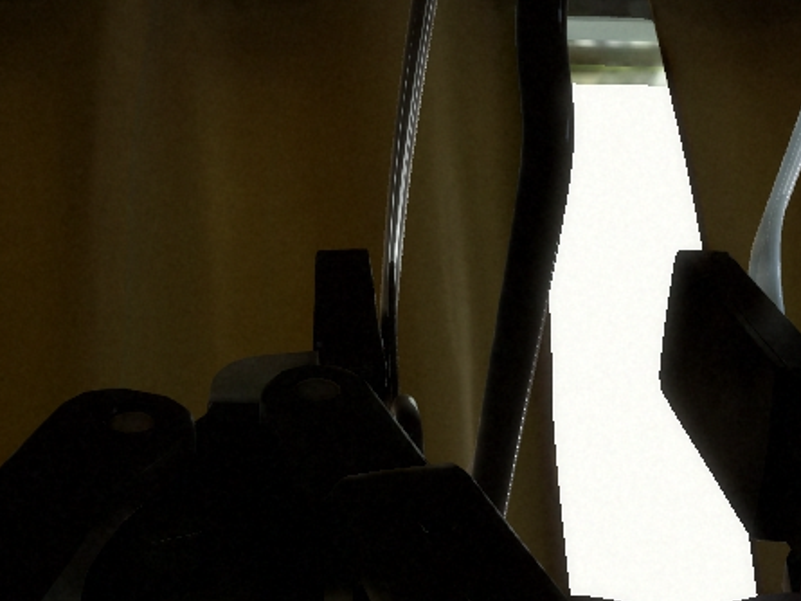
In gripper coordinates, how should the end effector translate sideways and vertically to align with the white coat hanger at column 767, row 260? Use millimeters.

Right 120 millimeters, down 76 millimeters

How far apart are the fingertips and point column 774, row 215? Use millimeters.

~233 millimeters

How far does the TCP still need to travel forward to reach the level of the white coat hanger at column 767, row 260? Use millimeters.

~198 millimeters

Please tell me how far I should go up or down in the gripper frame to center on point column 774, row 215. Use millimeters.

Down 59 millimeters

